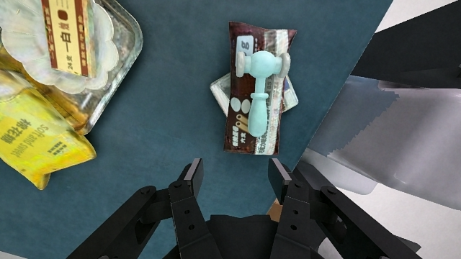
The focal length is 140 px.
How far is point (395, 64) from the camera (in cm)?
35.1
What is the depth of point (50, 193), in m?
0.339
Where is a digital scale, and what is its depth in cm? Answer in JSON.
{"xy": [221, 88], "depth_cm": 24.7}
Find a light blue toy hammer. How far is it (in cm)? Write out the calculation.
Position in the image: (262, 70)
Opposite edges: (263, 51), (263, 134)
Apparent span = 134 - 51 = 83 px
Physical span ≈ 11.6 cm
Distance from the camera = focal length * physical span / apparent span = 140 * 11.6 / 83 = 19.6 cm
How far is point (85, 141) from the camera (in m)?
0.278
